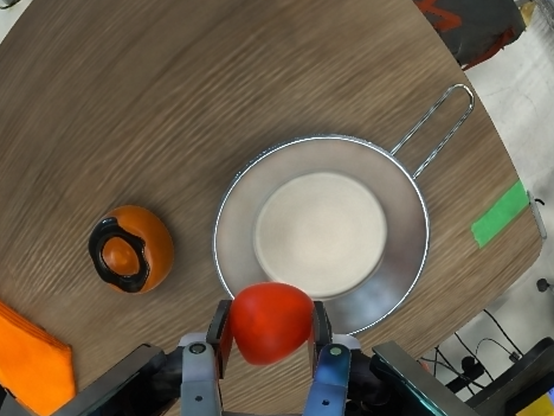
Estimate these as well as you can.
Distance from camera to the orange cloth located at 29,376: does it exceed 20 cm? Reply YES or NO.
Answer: YES.
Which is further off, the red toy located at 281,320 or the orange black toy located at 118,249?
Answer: The orange black toy, it's more distant.
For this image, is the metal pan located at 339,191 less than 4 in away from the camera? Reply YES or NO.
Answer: NO.
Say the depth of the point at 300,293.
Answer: Maybe 14.5 cm.
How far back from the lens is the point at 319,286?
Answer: It's 21.7 cm away.
